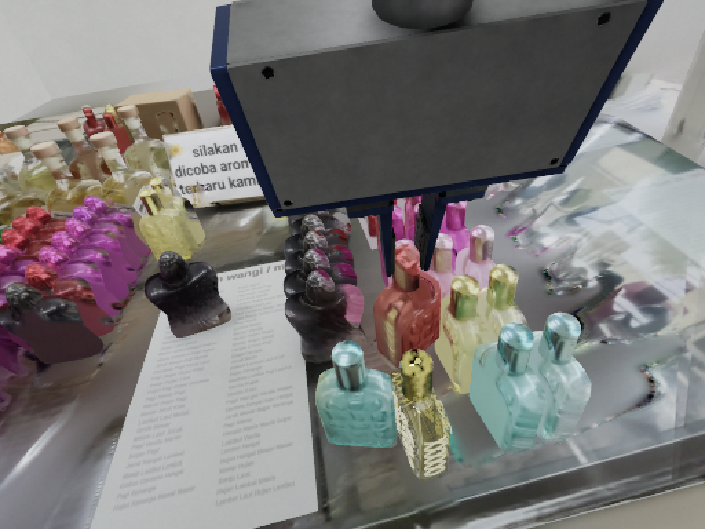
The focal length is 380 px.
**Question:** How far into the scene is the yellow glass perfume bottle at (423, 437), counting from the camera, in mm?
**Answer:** about 251 mm

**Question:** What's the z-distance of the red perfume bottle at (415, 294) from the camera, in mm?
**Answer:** about 298 mm

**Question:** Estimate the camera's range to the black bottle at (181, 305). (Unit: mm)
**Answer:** about 415 mm

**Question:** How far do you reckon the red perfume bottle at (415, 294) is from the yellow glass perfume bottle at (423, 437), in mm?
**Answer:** about 103 mm

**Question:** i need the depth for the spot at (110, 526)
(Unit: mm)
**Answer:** about 292 mm

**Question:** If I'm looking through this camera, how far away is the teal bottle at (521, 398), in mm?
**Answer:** about 258 mm

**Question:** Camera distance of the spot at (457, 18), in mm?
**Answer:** about 128 mm

